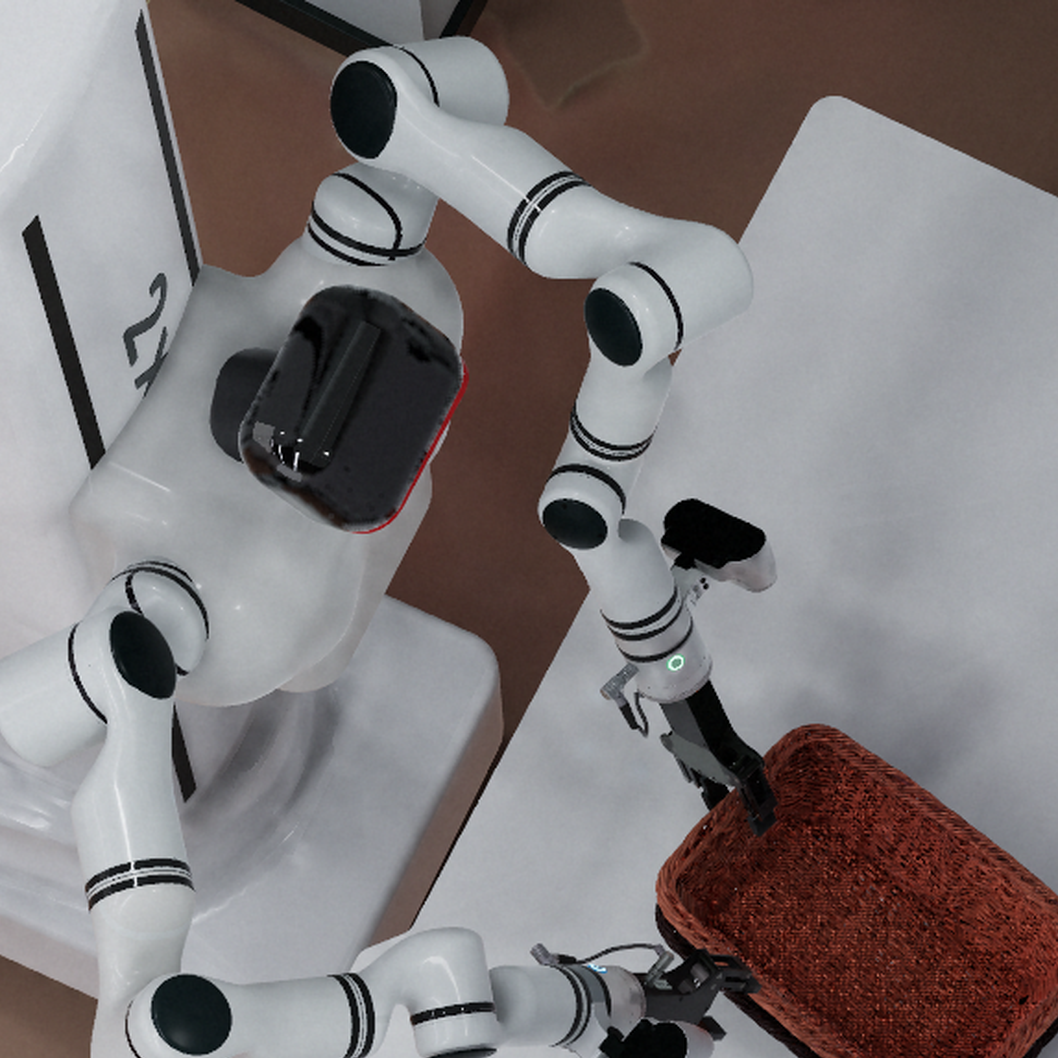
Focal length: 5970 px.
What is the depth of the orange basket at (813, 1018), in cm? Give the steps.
Physical size ≈ 29.4 cm
Edges: (725, 797), (1028, 1049)
Size in pixels = √((1028 − 725)² + (1049 − 797)²) = 394 px
Distance from the camera = focal length × physical size ÷ size in pixels = 5970 × 29.4 ÷ 394 = 445.5 cm
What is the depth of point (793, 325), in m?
4.681
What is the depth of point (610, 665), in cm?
460.3
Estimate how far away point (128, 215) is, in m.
3.892
